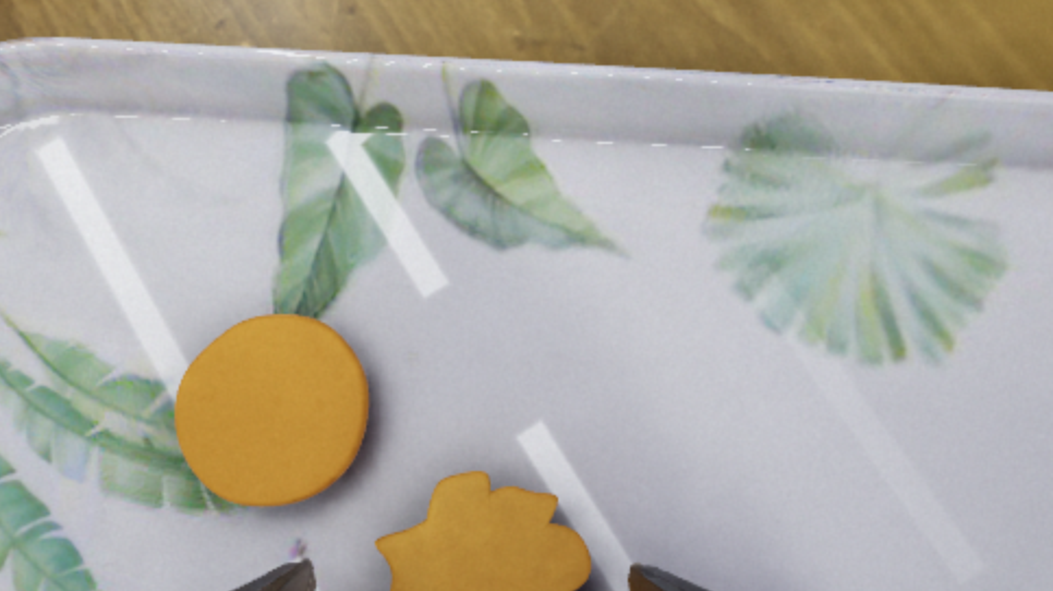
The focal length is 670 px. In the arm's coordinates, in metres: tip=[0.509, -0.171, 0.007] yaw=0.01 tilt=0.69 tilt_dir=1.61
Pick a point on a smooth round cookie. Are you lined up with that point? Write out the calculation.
Smooth round cookie: at (256, 380)
Spot straight below the gripper: (474, 529)
Offset right in the picture: about -0.050 m
Offset up in the picture: about 0.031 m
Picture right, in the arm's axes = (cos(yaw), sin(yaw)) = (cos(0.01), sin(0.01)) = (1.000, 0.010)
Picture up, in the arm's axes = (-sin(yaw), cos(yaw)) = (-0.010, 1.000)
Move = offset right * picture right + offset up * picture up = -0.050 * (1.000, 0.010) + 0.031 * (-0.010, 1.000) = (-0.050, 0.030) m
New position = tip + move = (0.509, -0.171) + (-0.050, 0.030) = (0.459, -0.141) m
Distance to move = sqrt((-0.050)^2 + 0.030^2) = 0.058 m
Lined up (within 0.02 m)? 0.058 >= 0.02, so no
